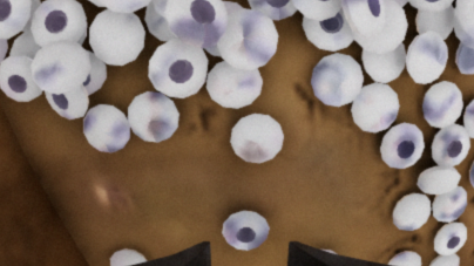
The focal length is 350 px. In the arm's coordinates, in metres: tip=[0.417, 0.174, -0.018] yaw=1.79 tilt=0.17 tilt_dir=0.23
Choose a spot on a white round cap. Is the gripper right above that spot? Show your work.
White round cap: pixel (244, 234)
Spot straight below the gripper: (248, 229)
Gap right in the picture ≈ -0.001 m
Gap up in the picture ≈ -0.002 m
Picture right, in the arm's axes = (cos(yaw), sin(yaw)) = (cos(1.79), sin(1.79)) = (-0.217, 0.976)
Picture up, in the arm's axes = (-sin(yaw), cos(yaw)) = (-0.976, -0.217)
Move = gap right * picture right + gap up * picture up = -0.001 * (-0.217, 0.976) + (-0.002) * (-0.976, -0.217) = (0.002, -0.001) m
Target = tip + move = (0.417, 0.174) + (0.002, -0.001) = (0.419, 0.173) m
Length of the move = sqrt(0.002^2 + (-0.001)^2) = 0.002 m
Lined up (within 0.02 m)? 0.002 < 0.02, so yes
